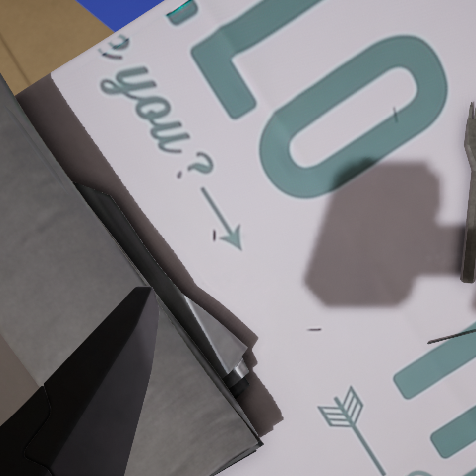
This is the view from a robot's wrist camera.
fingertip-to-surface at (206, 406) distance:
5.5 inches
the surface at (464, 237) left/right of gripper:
right
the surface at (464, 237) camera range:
10.6 inches
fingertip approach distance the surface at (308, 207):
4.8 inches
